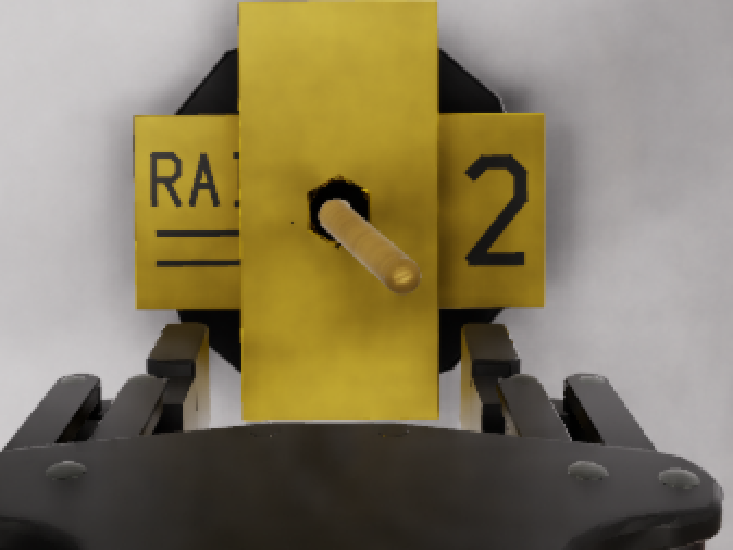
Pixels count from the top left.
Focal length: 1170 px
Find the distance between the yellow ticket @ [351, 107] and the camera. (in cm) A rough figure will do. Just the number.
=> 21
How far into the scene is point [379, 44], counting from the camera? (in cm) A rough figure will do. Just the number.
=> 21
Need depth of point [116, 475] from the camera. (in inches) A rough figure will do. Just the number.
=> 5
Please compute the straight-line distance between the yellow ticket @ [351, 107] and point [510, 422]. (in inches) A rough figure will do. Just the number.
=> 3
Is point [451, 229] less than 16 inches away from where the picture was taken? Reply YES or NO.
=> YES
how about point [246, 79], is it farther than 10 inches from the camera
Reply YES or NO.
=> NO
